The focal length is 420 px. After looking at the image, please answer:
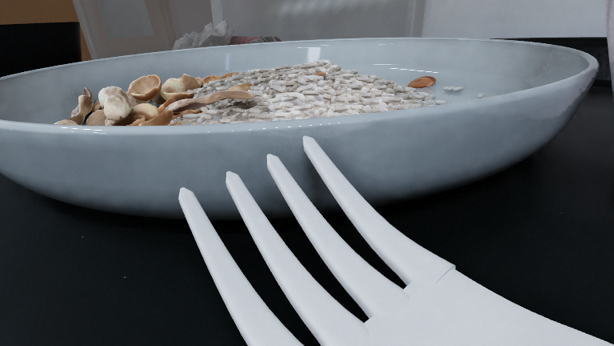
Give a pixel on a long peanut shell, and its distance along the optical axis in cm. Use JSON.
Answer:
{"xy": [242, 95], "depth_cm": 12.6}

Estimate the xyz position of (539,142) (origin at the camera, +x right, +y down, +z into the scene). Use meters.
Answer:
(0.046, -0.006, 0.085)

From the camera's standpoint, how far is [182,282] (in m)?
0.068

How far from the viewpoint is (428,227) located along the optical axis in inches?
3.17

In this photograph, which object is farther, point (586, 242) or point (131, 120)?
point (131, 120)

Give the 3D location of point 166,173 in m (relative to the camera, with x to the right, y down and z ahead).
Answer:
(-0.022, 0.000, 0.066)

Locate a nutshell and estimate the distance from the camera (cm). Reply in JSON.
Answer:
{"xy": [152, 86], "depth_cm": 17.4}

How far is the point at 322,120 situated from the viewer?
0.201ft

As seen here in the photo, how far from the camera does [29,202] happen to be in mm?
103

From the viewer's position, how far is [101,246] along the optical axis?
8.0 centimetres

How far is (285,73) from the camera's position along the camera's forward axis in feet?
0.508

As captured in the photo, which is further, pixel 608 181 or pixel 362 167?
pixel 608 181

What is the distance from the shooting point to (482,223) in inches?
3.18

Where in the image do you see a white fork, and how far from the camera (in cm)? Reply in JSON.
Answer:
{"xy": [430, 309], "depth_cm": 4.6}

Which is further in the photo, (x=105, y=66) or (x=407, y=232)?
(x=105, y=66)

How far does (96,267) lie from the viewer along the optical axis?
0.074 m

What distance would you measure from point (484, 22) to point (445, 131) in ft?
1.610

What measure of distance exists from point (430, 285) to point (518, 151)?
0.148ft

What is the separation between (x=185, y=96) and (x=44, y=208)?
3.00 inches
